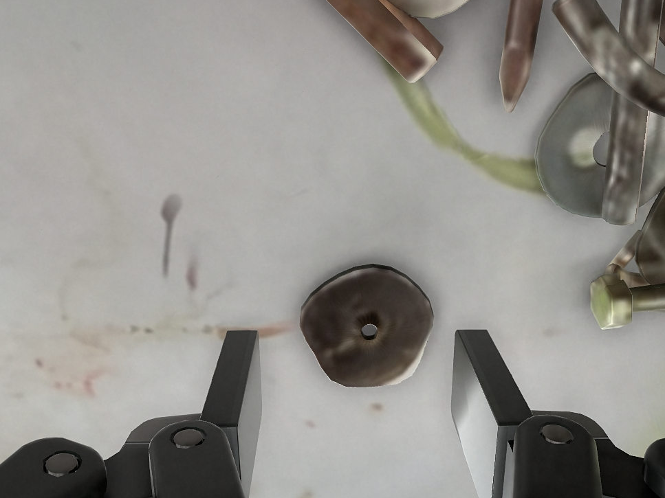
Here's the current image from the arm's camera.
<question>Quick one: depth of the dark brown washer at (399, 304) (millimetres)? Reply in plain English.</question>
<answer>From the lens, the dark brown washer at (399, 304) is about 167 mm away.</answer>
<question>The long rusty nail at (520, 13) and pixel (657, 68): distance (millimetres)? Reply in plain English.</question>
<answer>The distance of the long rusty nail at (520, 13) from pixel (657, 68) is about 39 mm.</answer>
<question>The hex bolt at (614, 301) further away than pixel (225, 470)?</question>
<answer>yes</answer>
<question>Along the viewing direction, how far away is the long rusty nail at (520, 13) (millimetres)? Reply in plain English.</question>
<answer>The long rusty nail at (520, 13) has a depth from the camera of 136 mm.</answer>
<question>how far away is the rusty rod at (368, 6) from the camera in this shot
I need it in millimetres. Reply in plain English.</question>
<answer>As far as I can tell, the rusty rod at (368, 6) is 138 mm from the camera.</answer>
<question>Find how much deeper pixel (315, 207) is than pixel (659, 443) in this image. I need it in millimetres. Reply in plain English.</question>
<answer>The depth gap between pixel (659, 443) and the farther pixel (315, 207) is 60 mm.</answer>
